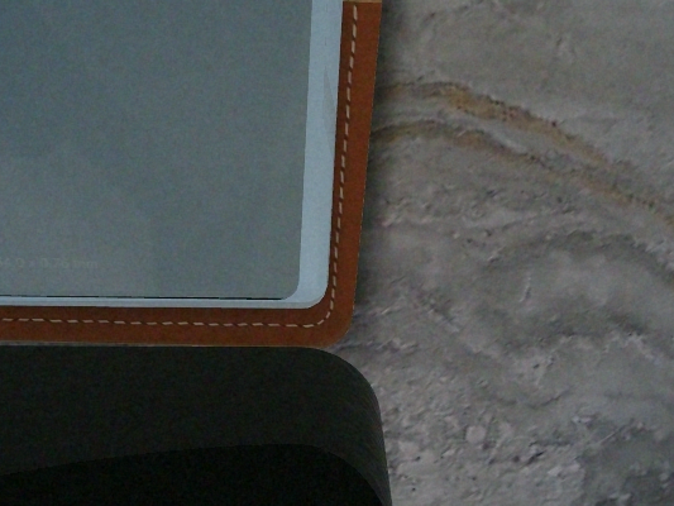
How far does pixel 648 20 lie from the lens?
145 millimetres

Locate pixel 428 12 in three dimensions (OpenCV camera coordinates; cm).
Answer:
(1.4, -3.6, 14.2)

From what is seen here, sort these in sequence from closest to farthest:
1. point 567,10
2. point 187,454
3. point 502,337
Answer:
point 187,454 < point 567,10 < point 502,337

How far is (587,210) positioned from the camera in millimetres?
159

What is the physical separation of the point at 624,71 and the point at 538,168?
0.020 metres

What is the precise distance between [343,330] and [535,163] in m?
0.042

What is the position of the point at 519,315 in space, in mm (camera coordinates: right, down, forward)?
(32, 11, 167)

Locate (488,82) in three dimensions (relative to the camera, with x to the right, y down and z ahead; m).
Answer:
(0.024, -0.027, 0.148)

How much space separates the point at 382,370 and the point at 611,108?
6.0 cm

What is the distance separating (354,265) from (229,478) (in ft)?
0.439

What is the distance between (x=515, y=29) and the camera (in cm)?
14.4

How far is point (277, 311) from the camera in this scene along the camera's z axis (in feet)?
0.510

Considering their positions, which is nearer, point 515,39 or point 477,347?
point 515,39

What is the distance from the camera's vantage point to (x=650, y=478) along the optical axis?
0.612 ft

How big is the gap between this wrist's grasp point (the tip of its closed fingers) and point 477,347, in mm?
70

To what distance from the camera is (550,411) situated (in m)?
0.177

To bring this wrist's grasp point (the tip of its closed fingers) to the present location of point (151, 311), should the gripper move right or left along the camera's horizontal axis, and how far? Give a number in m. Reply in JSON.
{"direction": "left", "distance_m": 0.026}

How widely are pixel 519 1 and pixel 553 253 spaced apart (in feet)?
0.144

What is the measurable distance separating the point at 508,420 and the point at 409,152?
58 millimetres

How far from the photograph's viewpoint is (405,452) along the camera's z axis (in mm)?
179

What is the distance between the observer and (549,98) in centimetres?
15.0

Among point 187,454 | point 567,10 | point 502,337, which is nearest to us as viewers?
point 187,454

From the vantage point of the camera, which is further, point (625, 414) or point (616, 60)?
point (625, 414)

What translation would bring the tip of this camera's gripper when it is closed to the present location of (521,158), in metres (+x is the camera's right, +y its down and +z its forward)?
(0.034, -0.024, 0.048)

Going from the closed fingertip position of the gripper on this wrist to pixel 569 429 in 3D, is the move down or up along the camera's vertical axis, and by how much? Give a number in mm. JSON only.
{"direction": "down", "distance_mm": 25}

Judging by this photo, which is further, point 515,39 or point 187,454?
point 515,39

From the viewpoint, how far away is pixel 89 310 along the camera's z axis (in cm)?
15.3
